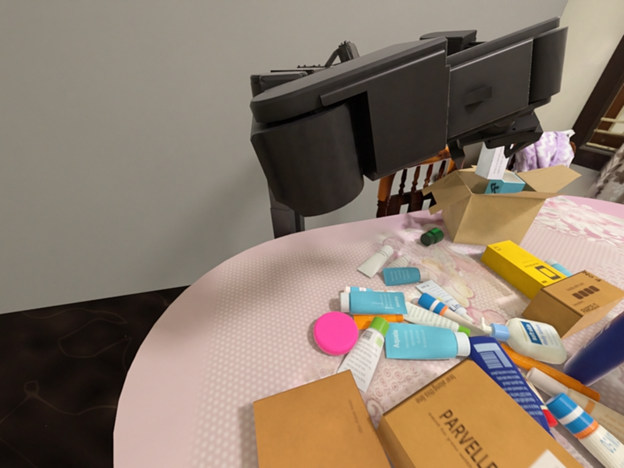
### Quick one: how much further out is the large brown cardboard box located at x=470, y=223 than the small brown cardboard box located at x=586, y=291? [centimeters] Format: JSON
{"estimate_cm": 25.3}

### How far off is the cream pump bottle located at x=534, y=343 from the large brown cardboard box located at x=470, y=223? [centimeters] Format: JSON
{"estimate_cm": 39.6}

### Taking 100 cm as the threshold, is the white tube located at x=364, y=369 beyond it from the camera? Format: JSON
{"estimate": false}

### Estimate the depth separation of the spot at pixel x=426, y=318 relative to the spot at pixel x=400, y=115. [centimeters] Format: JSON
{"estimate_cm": 37.5}

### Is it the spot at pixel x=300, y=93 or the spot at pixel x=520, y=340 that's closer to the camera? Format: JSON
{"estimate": "spot at pixel x=300, y=93"}

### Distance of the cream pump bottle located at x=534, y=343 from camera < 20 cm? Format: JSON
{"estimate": false}

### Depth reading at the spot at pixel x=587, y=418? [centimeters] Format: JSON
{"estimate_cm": 40.4}

